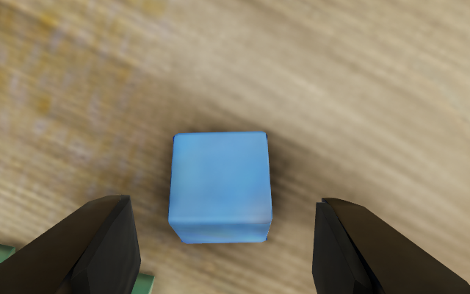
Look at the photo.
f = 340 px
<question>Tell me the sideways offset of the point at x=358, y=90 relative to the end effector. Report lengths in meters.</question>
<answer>right 0.041 m</answer>
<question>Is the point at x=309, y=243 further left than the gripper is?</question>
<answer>no</answer>
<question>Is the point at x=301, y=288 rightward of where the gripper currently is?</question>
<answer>yes</answer>
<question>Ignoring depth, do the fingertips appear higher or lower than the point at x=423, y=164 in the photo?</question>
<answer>lower</answer>
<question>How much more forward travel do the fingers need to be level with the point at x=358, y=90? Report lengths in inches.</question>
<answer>0.7 in</answer>
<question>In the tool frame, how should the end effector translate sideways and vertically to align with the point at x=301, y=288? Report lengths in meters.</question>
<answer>right 0.028 m, down 0.035 m</answer>
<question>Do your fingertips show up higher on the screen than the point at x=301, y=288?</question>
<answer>yes</answer>
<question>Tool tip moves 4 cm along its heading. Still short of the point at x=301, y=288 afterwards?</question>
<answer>no</answer>
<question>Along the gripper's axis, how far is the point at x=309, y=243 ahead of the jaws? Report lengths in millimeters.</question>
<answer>19 mm</answer>
